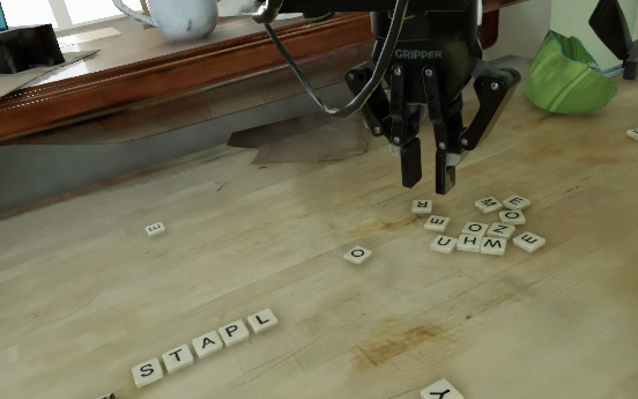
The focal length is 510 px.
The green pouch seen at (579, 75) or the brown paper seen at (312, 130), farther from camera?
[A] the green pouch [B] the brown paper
B
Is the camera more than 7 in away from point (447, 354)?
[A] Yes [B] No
A
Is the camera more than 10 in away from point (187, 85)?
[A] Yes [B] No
A
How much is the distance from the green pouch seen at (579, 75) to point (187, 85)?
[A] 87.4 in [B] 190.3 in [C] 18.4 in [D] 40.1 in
C
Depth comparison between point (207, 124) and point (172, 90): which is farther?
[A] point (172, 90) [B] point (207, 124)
B
